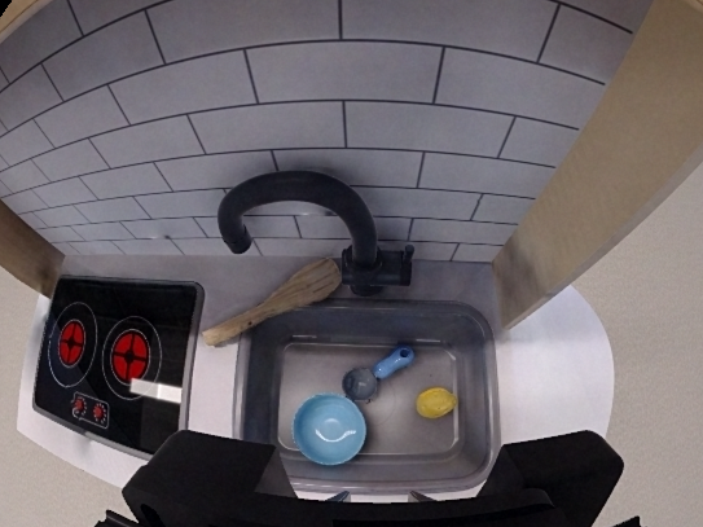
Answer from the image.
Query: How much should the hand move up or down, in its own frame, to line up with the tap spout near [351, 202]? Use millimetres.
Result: The up/down offset of the tap spout near [351, 202] from the tool axis, in the gripper frame, is 136 millimetres up.
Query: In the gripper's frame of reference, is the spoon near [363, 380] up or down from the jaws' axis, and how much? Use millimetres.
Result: The up/down move of the end effector in its own frame that lines it up with the spoon near [363, 380] is 40 millimetres down.
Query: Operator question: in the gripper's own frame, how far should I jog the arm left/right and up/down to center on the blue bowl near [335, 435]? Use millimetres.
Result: The gripper should go 44 millimetres to the left and 88 millimetres down.
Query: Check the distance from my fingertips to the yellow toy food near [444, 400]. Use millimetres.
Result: The gap is 179 millimetres.
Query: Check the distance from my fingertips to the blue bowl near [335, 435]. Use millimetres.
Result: The gap is 187 millimetres.
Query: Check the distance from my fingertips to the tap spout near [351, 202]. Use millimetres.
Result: The gap is 168 millimetres.
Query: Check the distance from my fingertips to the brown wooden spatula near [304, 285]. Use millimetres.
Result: The gap is 210 millimetres.
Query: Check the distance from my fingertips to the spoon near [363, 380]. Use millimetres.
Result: The gap is 198 millimetres.
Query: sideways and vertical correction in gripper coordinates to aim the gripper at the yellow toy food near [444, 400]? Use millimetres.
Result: In the gripper frame, pointing the fingers straight at the yellow toy food near [444, 400] calls for a shift of 64 millimetres to the right and 48 millimetres down.
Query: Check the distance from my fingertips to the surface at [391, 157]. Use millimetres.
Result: The gap is 194 millimetres.
